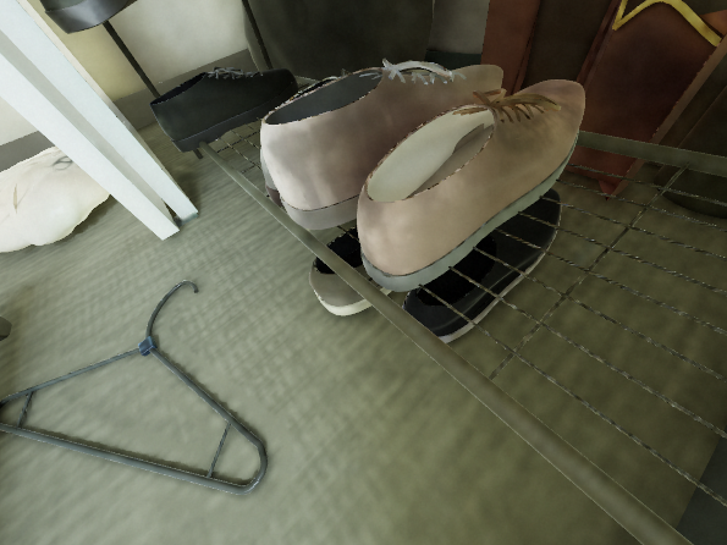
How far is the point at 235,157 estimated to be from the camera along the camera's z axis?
0.673 meters

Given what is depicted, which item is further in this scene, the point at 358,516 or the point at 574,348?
the point at 574,348

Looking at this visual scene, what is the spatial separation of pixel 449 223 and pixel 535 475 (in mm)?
215

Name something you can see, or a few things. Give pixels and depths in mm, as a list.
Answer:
- clothes hanger (144, 350): 337 mm
- beige shoe (420, 218): 149 mm
- wire shoe rack (623, 501): 104 mm
- black shoe (210, 92): 448 mm
- long white slab (92, 102): 368 mm

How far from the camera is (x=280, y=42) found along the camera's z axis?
71.1 cm

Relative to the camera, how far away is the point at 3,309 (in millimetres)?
459

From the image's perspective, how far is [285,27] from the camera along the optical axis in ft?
2.170

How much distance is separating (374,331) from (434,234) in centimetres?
17.2

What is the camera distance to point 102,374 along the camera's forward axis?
0.336 m

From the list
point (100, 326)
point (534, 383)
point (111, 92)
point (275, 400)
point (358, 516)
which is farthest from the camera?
point (111, 92)

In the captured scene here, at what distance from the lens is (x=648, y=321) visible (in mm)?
257

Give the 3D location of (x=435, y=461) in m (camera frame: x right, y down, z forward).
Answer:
(0.063, 0.165, 0.219)

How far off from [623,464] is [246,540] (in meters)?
0.311

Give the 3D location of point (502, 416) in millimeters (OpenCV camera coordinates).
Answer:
(74, 76, 133)

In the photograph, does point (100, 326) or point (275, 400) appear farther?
point (100, 326)

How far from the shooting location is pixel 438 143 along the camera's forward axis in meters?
0.224

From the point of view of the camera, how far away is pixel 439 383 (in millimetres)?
256

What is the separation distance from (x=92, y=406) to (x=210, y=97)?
492 mm
